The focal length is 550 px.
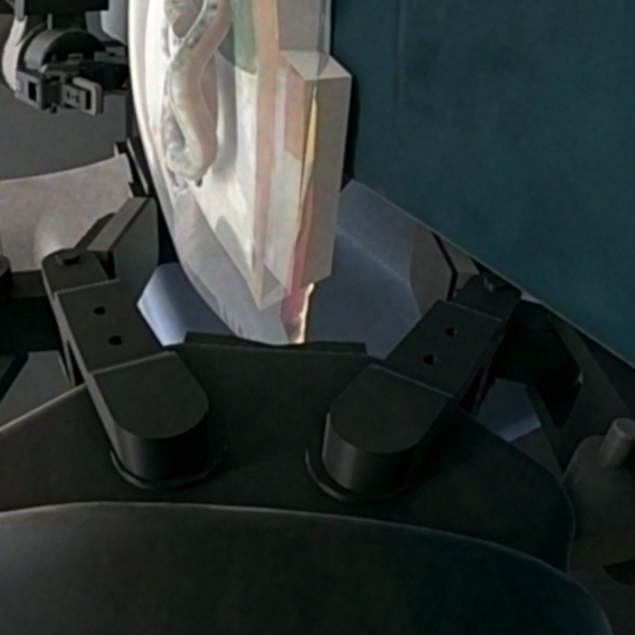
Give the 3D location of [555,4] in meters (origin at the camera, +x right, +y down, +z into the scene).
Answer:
(0.039, -0.048, 0.070)

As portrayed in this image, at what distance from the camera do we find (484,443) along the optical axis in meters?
0.074

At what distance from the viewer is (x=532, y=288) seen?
0.303 ft

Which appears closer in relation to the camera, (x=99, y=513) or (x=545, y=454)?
(x=99, y=513)

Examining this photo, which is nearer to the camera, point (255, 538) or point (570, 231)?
point (255, 538)

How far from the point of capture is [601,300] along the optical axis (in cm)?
7.8

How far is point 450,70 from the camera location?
0.319ft

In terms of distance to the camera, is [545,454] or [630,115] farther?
[545,454]

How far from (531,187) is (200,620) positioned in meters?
0.084

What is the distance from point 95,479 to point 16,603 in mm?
39

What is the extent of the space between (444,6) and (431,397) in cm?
7.6

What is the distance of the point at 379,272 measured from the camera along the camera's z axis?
42.7 centimetres

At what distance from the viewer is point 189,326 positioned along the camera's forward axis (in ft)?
1.168

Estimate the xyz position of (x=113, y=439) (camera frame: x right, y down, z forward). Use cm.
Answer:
(-2.5, 1.6, 6.5)

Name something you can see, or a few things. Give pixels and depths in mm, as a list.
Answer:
- clear bag (240, 88): 132 mm

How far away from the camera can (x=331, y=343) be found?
94 millimetres

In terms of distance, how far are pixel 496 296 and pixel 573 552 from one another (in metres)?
0.055

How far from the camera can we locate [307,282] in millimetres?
154
